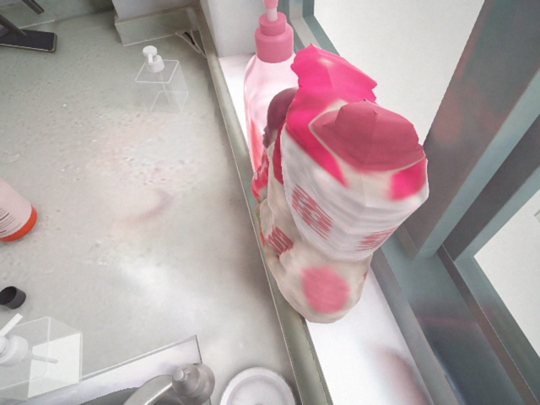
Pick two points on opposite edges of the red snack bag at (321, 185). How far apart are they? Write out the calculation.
Real span ≈ 12.1 cm
Edge pixels: (263, 147), (392, 233)
Span in the image = √((392 - 263)² + (233 - 147)²) = 155 px
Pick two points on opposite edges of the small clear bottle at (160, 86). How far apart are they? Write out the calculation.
Real span ≈ 9.2 cm
Edge pixels: (137, 86), (187, 86)
Span in the image = 187 - 137 = 50 px
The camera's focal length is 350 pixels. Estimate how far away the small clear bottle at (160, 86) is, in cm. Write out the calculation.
Distance = focal length · real span / span in the image = 350 · 9.2 / 50 = 64.4 cm
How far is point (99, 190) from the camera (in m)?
0.572
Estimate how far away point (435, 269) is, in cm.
35.2
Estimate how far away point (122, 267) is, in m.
0.493
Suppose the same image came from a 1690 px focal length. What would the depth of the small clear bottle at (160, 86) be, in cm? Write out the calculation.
Distance = focal length · real span / span in the image = 1690 · 9.2 / 50 = 311.0 cm
